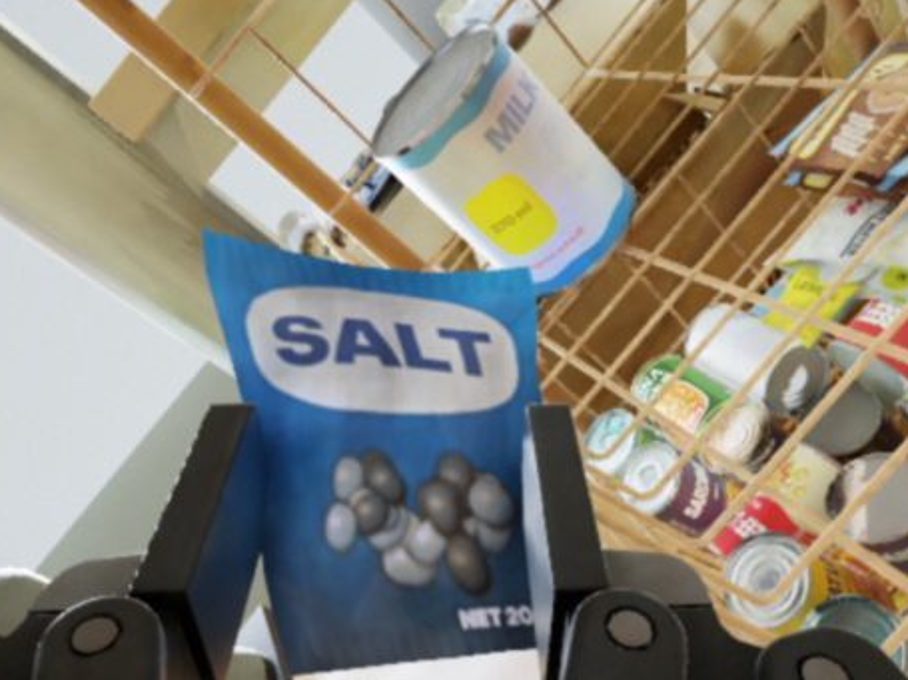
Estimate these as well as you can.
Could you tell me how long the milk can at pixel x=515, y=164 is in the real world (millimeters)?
124 mm.
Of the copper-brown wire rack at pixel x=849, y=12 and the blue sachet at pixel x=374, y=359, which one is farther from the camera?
The copper-brown wire rack.
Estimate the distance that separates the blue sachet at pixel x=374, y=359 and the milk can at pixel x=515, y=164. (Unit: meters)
0.208 m.
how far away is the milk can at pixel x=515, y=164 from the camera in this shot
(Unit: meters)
0.318 m.
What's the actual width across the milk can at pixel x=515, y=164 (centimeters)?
6.9 cm.
